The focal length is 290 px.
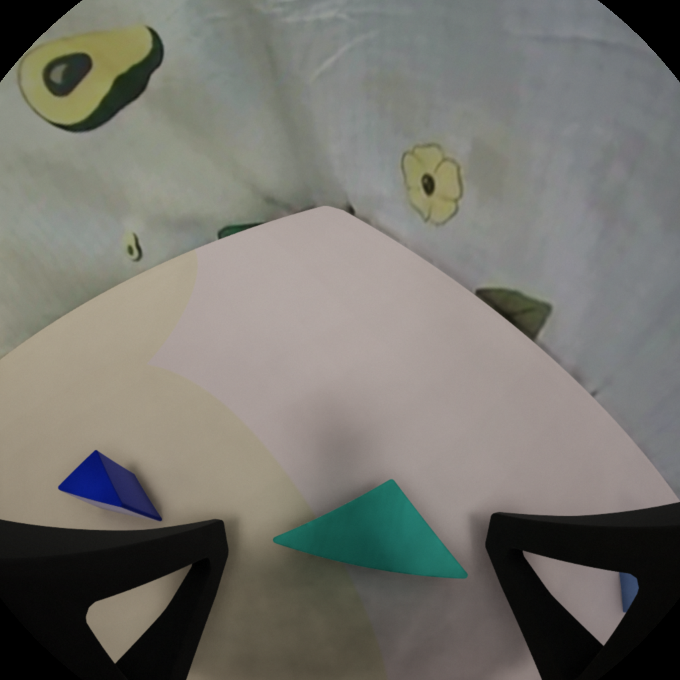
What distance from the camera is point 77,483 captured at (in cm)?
6.9

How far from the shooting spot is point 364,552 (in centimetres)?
6.4

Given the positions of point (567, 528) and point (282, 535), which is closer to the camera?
point (567, 528)

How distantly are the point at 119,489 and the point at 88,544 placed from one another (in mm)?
62

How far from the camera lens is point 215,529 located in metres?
0.069

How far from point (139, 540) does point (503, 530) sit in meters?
0.095

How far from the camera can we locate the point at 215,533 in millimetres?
68

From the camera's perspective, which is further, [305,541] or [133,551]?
[305,541]

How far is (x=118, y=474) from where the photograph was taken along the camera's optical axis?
0.083 m

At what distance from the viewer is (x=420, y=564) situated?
0.199ft

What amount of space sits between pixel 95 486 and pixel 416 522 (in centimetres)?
10.8

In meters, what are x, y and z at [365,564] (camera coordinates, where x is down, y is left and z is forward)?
(0.059, -0.007, 0.061)

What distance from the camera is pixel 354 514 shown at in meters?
0.071

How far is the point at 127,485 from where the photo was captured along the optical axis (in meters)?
0.083

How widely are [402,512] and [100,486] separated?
102 millimetres

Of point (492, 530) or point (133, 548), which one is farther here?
point (492, 530)

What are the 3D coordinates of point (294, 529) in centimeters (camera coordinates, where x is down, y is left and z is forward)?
(5.2, 1.2, 6.8)
